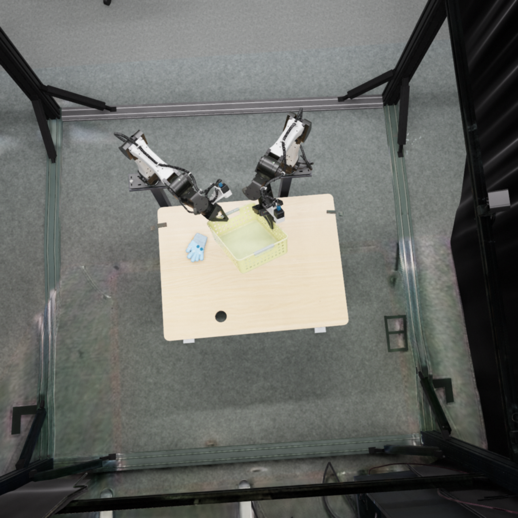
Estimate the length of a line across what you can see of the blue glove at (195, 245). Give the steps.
True size ~ 13.3 cm
Opposite edges: (193, 262), (198, 233)
Size in pixels = sqrt((198 - 193)**2 + (262 - 233)**2) = 29 px
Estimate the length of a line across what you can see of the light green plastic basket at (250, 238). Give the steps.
True size ~ 22.3 cm
Opposite edges: (221, 249), (275, 223)
Size in pixels = sqrt((275 - 221)**2 + (249 - 223)**2) = 60 px
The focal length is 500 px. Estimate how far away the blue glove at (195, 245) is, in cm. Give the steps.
Distance = focal length * true size / size in pixels = 500 * 13.3 / 29 = 229.3 cm
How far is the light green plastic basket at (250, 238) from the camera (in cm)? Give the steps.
Distance = focal length * true size / size in pixels = 500 * 22.3 / 60 = 185.8 cm
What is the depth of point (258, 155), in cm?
298.4
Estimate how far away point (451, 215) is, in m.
2.930
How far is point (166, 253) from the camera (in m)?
2.222
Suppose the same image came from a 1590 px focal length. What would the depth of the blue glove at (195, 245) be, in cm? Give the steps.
Distance = focal length * true size / size in pixels = 1590 * 13.3 / 29 = 729.2 cm
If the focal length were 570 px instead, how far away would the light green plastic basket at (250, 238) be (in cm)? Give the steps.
Distance = focal length * true size / size in pixels = 570 * 22.3 / 60 = 211.8 cm
